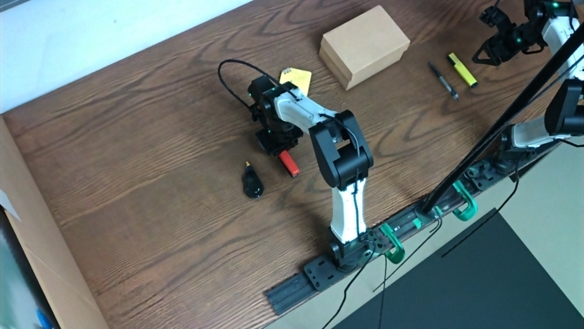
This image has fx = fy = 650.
If I'm looking through this camera, how far away is the pen at (x=436, y=71)? Report lengths in metres. Just the number.
1.84
If I'm looking through this camera, how far away is the cardboard box at (x=376, y=31)? Report lengths in metres. Just the number.
1.76
If I'm looking through this camera, how far away is the black correction tape at (x=252, y=179)? Report lengths in metres. Just the number.
1.65
If I'm looking through this camera, how far away is the spot at (x=507, y=255)? Report lengths in metres. Just the number.
2.44
If I'm looking through this camera, how far away is the spot at (x=214, y=39)? Report lengths in metres. Just the number.
1.82
